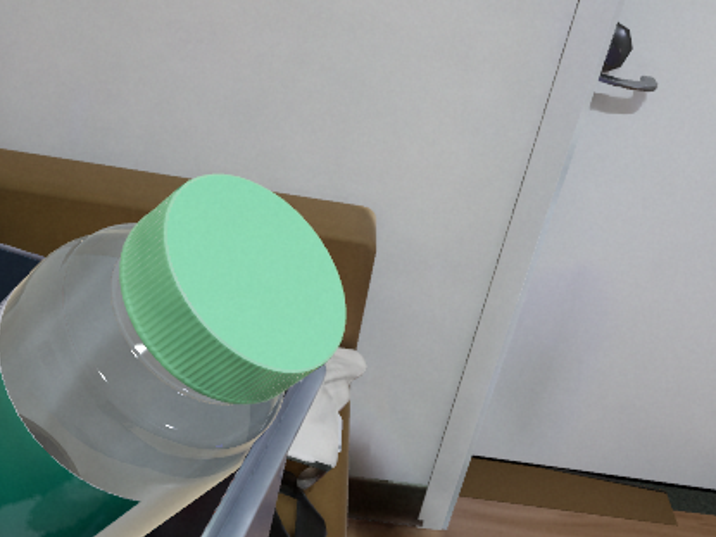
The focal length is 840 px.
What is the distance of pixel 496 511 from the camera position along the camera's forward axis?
68.96 inches

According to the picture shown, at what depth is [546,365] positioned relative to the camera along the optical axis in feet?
5.643

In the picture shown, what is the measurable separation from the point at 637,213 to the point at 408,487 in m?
0.684

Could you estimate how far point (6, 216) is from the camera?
1.191m

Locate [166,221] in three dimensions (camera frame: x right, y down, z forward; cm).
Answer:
(-4.5, -1.1, 20.4)

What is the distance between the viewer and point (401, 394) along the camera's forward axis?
4.934 ft

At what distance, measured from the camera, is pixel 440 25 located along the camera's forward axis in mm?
1146

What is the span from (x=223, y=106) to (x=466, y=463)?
81.6 centimetres

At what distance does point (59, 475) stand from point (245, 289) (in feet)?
0.216

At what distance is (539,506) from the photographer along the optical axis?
1.781 meters

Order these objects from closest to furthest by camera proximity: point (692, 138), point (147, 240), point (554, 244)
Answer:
point (147, 240) < point (692, 138) < point (554, 244)

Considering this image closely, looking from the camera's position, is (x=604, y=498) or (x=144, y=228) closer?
(x=144, y=228)

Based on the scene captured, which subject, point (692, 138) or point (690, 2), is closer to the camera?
point (690, 2)

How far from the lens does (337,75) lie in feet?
3.905

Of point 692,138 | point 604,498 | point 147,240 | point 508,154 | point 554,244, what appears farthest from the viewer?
point 604,498

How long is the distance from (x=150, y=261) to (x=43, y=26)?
1.087 m

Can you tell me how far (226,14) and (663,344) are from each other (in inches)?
42.83

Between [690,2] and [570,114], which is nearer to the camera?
[570,114]

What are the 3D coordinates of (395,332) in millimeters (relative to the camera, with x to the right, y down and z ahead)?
(66, 109, 1430)

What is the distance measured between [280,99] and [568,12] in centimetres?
42.5

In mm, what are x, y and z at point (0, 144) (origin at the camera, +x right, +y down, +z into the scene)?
(-518, -182, 1265)

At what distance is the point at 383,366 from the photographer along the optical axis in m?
1.471

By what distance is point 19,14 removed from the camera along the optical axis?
1.161 meters
